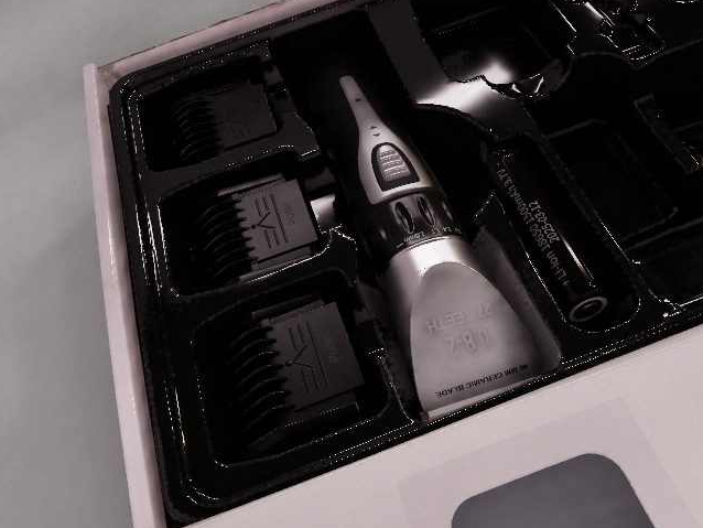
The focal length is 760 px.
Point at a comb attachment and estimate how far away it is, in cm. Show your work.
Pixel: (265, 366)
Edge pixels: (223, 396), (354, 354)
Apparent size = sqrt((354 - 223)**2 + (396 - 354)**2) = 138 px
Physical size ~ 4.3 cm
Depth = focal length * physical size / apparent size = 760 * 4.3 / 138 = 23.7 cm
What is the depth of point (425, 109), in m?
0.289
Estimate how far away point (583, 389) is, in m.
0.200
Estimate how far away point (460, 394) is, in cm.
23.0
